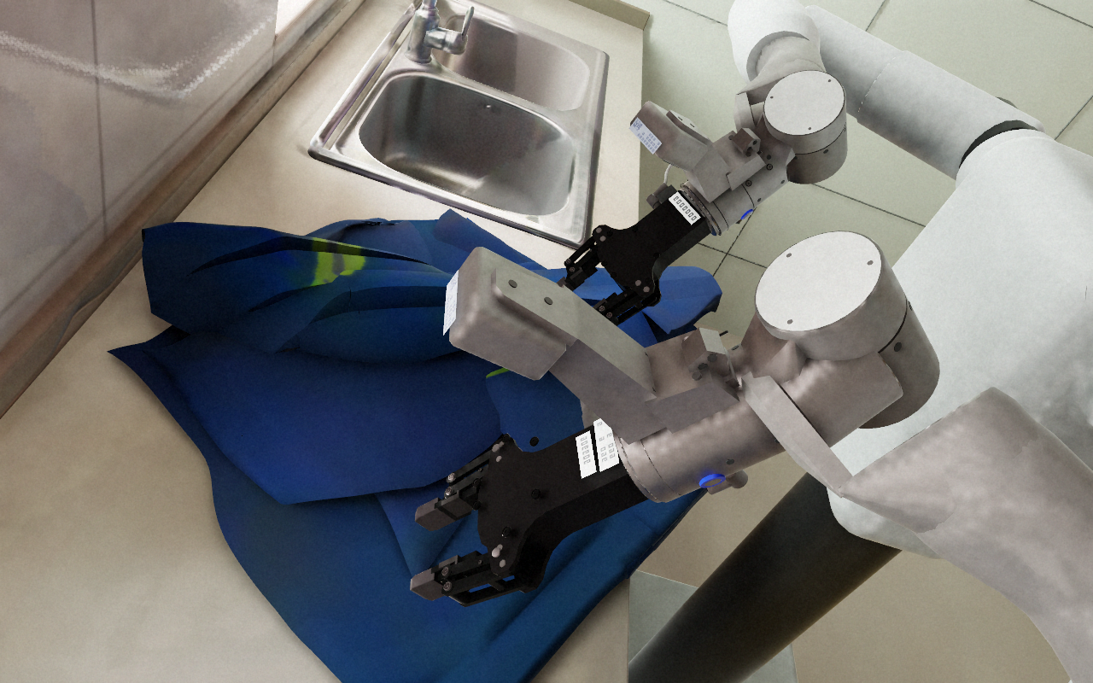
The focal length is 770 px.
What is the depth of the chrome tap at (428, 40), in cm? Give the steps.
True size ≈ 9.9 cm
Edge pixels: (422, 63), (437, 8)
Size in pixels = √((437 − 422)² + (63 − 8)²) = 57 px
Depth = focal length × true size / size in pixels = 770 × 9.9 / 57 = 133.7 cm
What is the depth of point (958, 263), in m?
0.68
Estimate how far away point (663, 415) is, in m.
0.36
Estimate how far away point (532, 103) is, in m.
1.43
